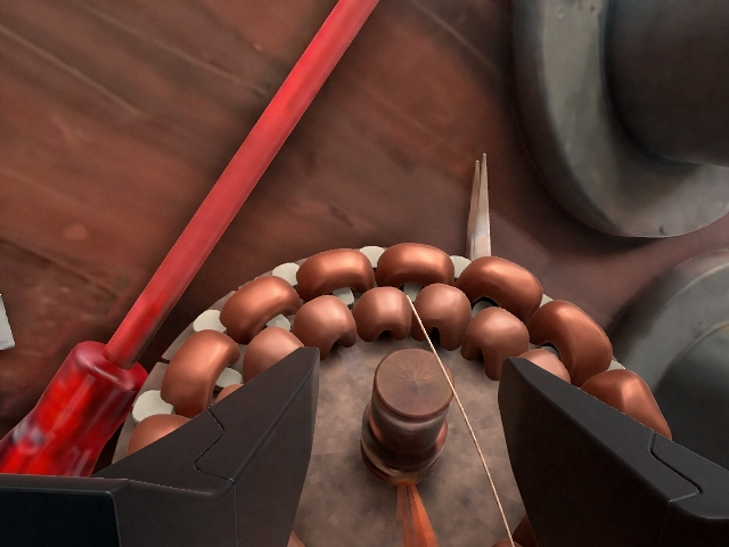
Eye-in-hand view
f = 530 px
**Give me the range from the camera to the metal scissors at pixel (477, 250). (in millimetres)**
186 mm

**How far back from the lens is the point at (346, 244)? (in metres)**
0.171 m

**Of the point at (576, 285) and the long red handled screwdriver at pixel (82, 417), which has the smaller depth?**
the long red handled screwdriver at pixel (82, 417)

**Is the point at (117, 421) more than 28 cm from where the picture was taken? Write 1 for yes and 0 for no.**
0

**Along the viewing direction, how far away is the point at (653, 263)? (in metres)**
0.231 m

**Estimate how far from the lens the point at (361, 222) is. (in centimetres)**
17.1 cm

